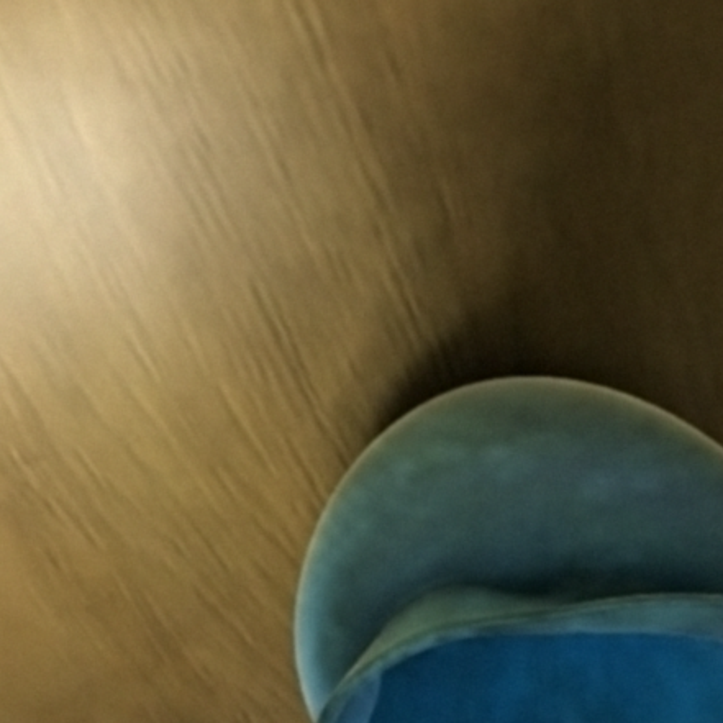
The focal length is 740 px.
The range from the camera to the small blue pot seen at <502, 672> is 201 millimeters.
The estimated distance from the surface at <72, 377> to the surface at <710, 663> is 157 millimeters.
Straight-line distance, the surface at <330, 97> to the small blue pot seen at <502, 672>: 148 millimeters.
